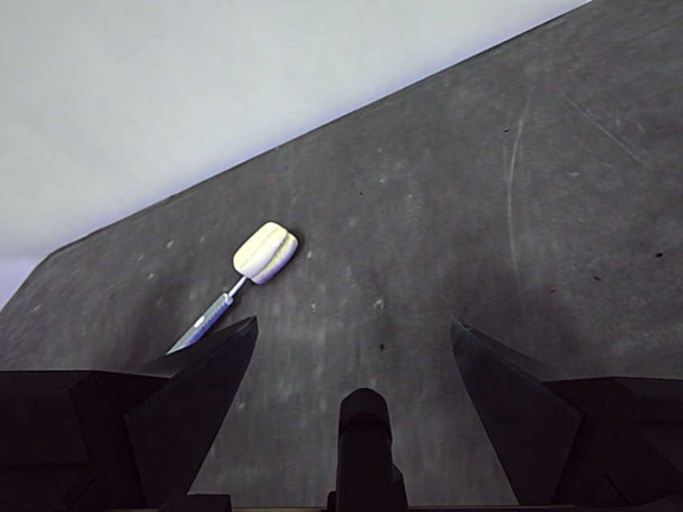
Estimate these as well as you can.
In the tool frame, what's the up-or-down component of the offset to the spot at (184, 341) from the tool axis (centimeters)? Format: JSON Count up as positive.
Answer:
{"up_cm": -12}
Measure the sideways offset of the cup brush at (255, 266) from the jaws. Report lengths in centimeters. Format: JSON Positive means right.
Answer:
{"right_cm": -12}
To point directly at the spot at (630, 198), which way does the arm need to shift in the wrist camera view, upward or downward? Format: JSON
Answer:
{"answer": "up"}
